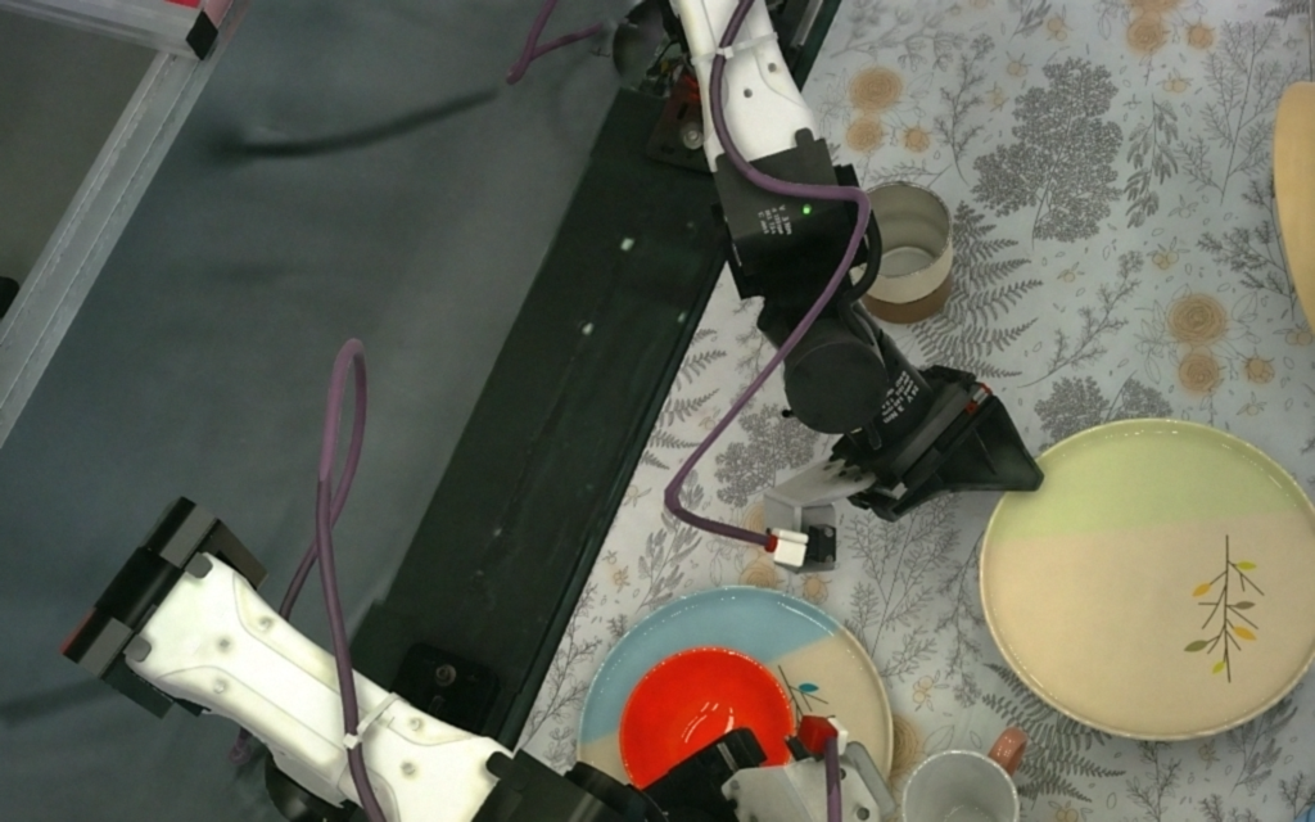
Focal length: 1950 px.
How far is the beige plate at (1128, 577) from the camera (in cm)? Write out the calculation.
Actual span ≈ 20.7 cm
Opposite edges: (1146, 417), (1146, 739)
Apparent span = 739 - 417 = 322 px
Distance = focal length · actual span / apparent span = 1950 · 20.7 / 322 = 125.4 cm
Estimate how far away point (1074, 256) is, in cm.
138.7
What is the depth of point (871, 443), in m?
1.135
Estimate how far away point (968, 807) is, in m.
1.233
